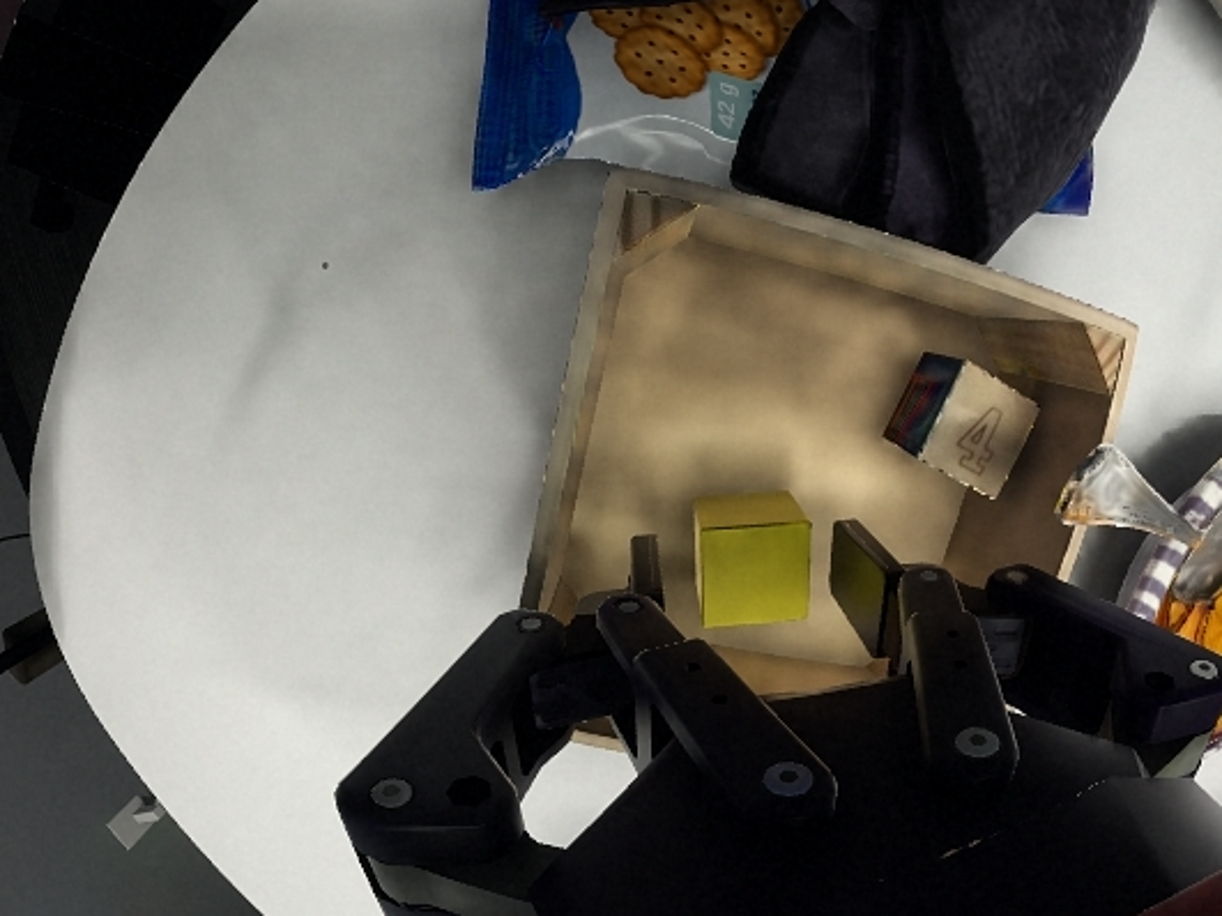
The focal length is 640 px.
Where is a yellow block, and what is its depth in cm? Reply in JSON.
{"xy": [762, 532], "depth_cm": 15.8}
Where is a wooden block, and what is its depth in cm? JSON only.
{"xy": [974, 426], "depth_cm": 15.1}
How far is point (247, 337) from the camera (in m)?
0.192
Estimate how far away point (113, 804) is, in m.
0.797
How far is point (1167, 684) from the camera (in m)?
0.066
